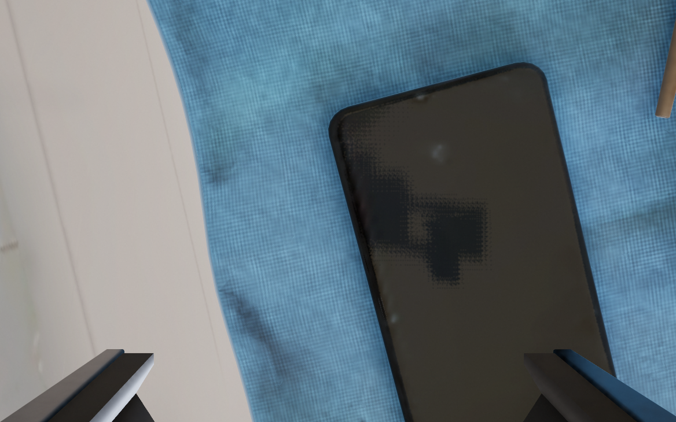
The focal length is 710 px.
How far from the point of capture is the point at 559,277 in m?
0.263

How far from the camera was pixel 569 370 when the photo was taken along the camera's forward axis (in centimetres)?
16.1

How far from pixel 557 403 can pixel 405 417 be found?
0.404ft

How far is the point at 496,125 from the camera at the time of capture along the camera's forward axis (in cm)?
25.7

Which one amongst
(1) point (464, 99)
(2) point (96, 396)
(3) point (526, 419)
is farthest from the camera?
(1) point (464, 99)

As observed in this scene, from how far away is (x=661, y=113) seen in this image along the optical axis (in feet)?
0.859

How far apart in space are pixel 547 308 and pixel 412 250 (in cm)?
5.4

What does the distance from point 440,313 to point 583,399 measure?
12.4cm

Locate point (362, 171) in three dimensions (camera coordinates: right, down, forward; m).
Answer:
(0.009, -0.014, 0.259)

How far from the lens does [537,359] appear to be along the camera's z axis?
0.170 m

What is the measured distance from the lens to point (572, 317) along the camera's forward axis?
10.42 inches

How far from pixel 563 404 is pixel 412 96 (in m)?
0.138

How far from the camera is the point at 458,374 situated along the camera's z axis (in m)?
0.268

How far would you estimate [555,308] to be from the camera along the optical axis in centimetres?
26.4

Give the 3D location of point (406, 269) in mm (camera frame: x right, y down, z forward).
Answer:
(25, 21, 263)

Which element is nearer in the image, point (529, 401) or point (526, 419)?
point (526, 419)

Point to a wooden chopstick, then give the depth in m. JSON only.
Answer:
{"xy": [665, 94], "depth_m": 0.261}

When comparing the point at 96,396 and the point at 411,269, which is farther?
the point at 411,269
